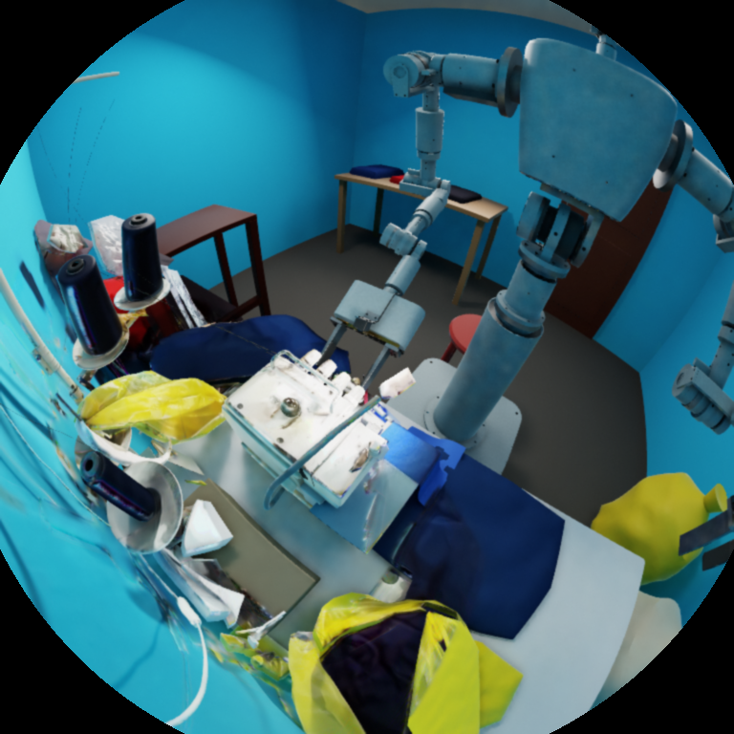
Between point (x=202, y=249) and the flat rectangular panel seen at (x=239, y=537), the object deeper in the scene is point (x=202, y=249).
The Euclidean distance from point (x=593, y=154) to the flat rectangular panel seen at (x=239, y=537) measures 78.3 cm.
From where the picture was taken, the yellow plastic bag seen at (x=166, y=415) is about 34.8 cm away.
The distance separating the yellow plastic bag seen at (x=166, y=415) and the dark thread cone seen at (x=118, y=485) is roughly 18.7 cm.
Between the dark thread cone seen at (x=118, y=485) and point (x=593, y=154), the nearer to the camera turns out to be the dark thread cone seen at (x=118, y=485).
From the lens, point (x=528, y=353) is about 62.7 cm away.
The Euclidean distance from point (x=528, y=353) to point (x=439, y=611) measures 59.4 cm.
